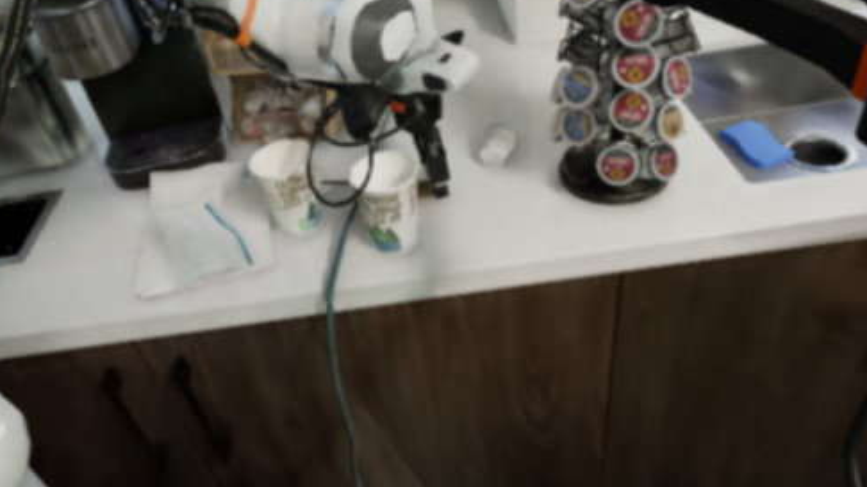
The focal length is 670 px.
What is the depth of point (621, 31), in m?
0.723
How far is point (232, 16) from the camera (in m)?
0.677
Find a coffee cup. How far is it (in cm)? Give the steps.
Location: (284, 184)
Endpoints: (276, 141), (292, 237)
Size in pixels = sqrt((292 - 276)^2 + (237 - 141)^2) = 97 px
Actual size ≈ 13.4 cm
Depth = focal length * actual size / size in pixels = 670 * 13.4 / 97 = 92.6 cm
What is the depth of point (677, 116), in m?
0.815
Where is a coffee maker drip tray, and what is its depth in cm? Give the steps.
Location: (193, 138)
Endpoints: (103, 160), (221, 133)
Size in pixels = sqrt((221 - 103)^2 + (160 - 133)^2) = 121 px
Actual size ≈ 19.8 cm
Depth = focal length * actual size / size in pixels = 670 * 19.8 / 121 = 109.6 cm
